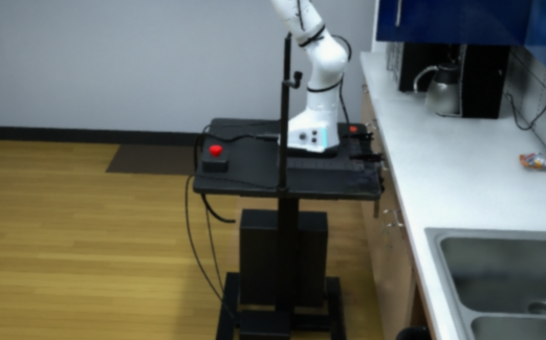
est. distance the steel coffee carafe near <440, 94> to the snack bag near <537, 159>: 2 feet
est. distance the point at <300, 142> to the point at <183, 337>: 3 feet
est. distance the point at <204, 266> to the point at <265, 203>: 2 feet
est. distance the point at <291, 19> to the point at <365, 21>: 7 feet
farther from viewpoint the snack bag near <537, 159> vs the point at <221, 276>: the point at <221, 276>
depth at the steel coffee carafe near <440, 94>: 10 feet
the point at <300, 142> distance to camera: 8 feet
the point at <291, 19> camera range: 7 feet
